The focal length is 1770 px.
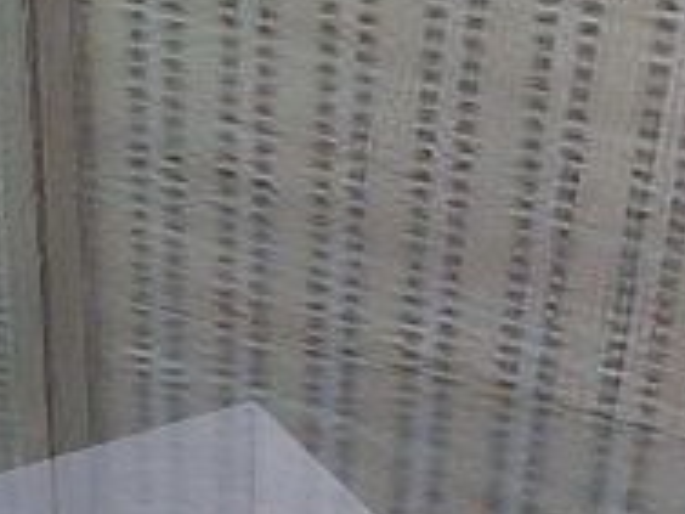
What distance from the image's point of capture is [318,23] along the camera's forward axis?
0.981m

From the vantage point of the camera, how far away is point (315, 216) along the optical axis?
3.408 ft

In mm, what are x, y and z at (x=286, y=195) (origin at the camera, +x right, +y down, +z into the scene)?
(-33, -36, 1042)

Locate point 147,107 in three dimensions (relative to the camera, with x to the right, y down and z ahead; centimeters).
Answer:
(-11.5, -8.9, 106.6)

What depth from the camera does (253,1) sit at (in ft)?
3.269

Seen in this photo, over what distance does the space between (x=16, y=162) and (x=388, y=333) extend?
264 millimetres

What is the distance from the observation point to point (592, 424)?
3.293 ft

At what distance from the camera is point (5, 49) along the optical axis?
1.094m

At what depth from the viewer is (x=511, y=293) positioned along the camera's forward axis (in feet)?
3.259

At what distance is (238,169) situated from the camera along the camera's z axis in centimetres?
105.2

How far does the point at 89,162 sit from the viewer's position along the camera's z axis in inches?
43.64

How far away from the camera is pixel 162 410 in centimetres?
117.0

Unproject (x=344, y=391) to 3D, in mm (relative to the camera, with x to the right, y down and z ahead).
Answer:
(1, 82, 1085)

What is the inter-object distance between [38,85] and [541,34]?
0.336 meters
